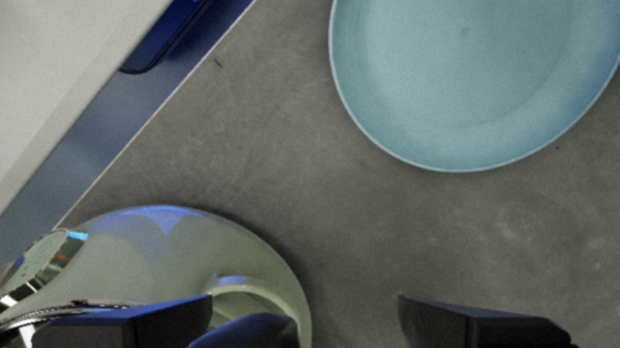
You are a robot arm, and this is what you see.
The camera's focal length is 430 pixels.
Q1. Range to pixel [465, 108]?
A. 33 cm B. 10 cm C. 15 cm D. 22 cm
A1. A

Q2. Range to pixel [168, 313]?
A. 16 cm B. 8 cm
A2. A

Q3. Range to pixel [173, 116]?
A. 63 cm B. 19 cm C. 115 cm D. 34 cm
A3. D

